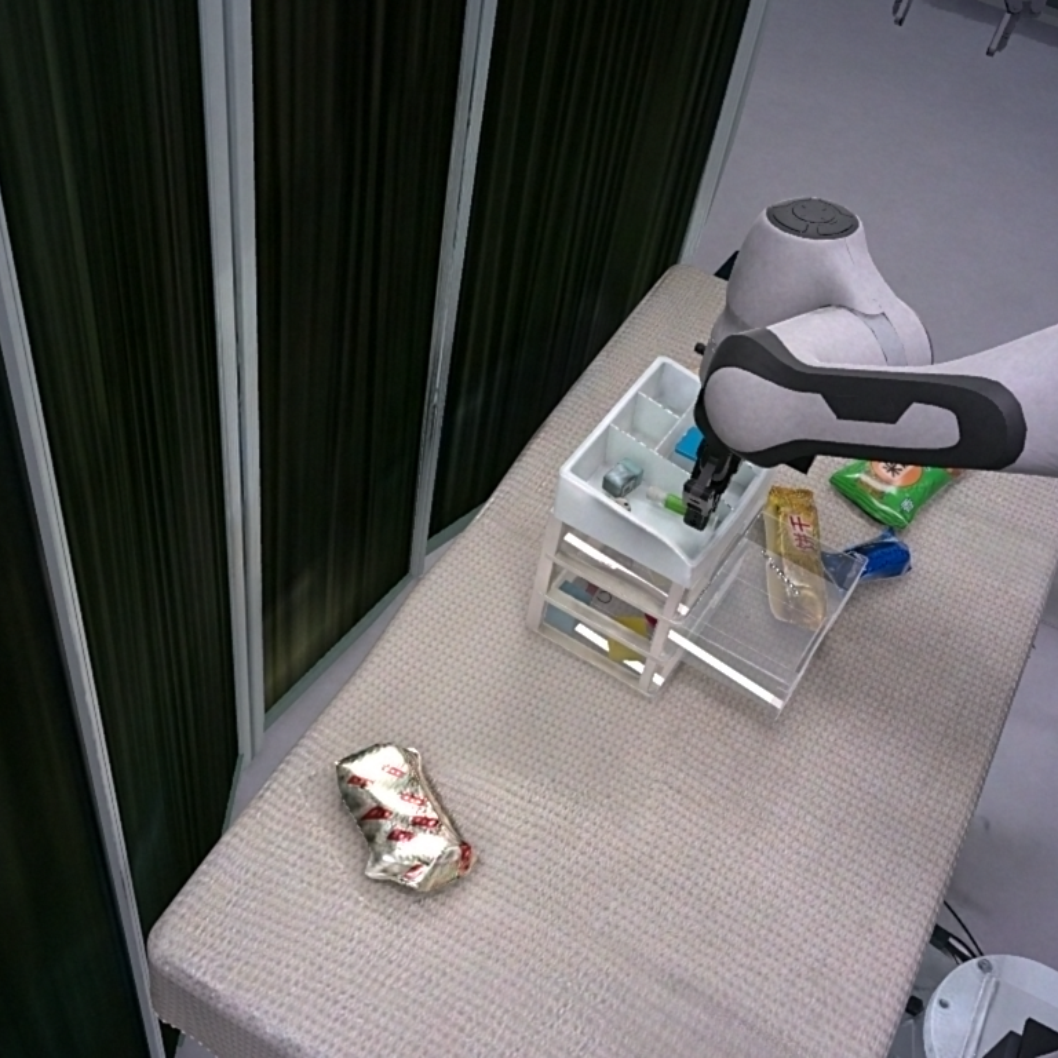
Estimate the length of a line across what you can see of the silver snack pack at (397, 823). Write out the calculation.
Real span ≈ 14.9 cm
Endpoints: (356, 750), (435, 889)
Span in the image = √((435 - 356)² + (889 - 750)²) = 160 px
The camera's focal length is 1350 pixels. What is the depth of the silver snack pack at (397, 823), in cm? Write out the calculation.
Distance = focal length · real span / span in the image = 1350 · 14.9 / 160 = 125.7 cm
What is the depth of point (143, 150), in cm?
105.7
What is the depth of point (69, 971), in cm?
129.4
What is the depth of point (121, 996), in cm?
143.3
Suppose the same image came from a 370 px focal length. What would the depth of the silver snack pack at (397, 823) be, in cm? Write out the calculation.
Distance = focal length · real span / span in the image = 370 · 14.9 / 160 = 34.5 cm
